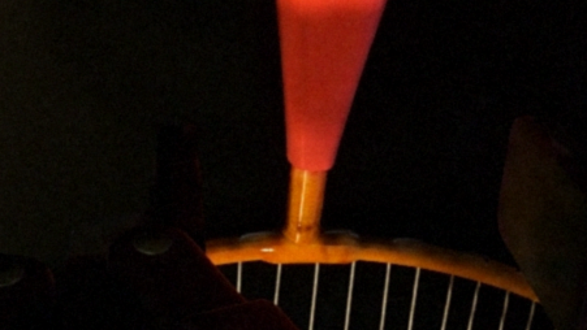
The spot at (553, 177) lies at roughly 15 cm from the camera.
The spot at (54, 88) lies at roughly 24 cm from the camera.
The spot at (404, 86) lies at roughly 26 cm from the camera.
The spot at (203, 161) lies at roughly 26 cm from the camera.
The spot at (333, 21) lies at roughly 23 cm from the camera.
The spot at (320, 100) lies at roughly 24 cm from the camera.
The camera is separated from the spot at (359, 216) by 27 cm.
